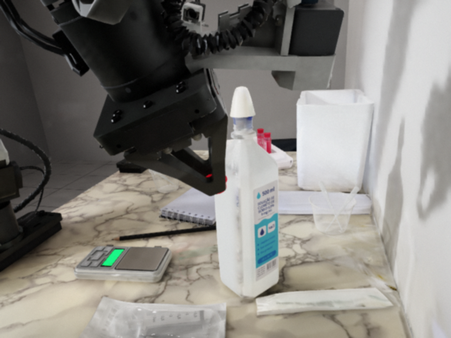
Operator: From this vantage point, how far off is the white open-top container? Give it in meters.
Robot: 0.608 meters
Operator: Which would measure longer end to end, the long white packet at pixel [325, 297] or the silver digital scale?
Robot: the long white packet
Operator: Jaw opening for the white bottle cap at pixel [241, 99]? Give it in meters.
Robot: 0.020 meters
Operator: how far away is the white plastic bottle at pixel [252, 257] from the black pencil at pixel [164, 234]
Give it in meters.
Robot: 0.211 meters
